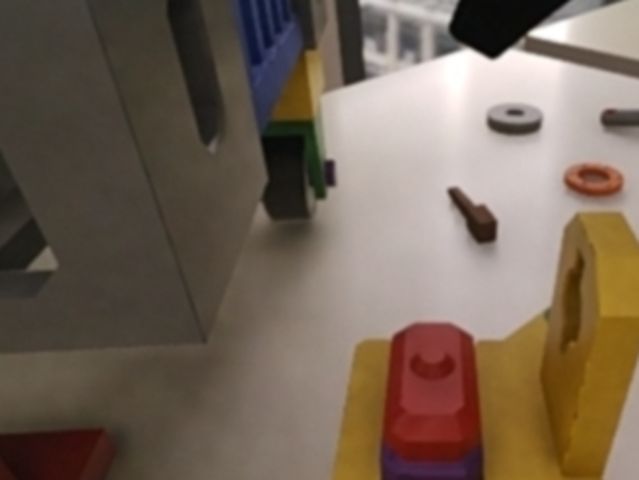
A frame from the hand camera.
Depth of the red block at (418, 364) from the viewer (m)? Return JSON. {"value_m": 0.125}
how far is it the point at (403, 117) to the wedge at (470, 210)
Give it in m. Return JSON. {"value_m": 0.194}
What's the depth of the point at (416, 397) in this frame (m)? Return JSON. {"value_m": 0.118}
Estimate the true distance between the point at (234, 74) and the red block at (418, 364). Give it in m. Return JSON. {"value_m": 0.077}
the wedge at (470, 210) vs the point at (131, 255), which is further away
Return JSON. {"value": "wedge at (470, 210)"}
